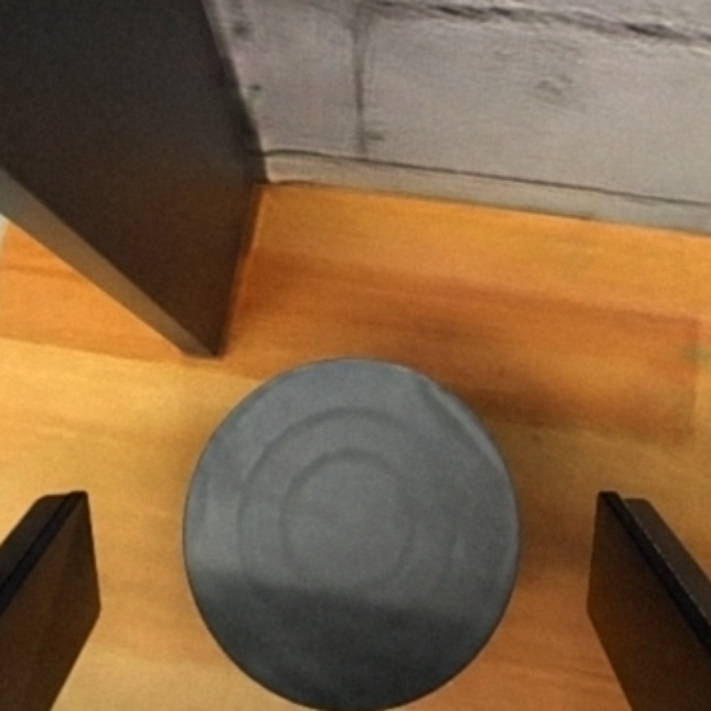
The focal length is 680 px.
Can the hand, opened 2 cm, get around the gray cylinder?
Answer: no
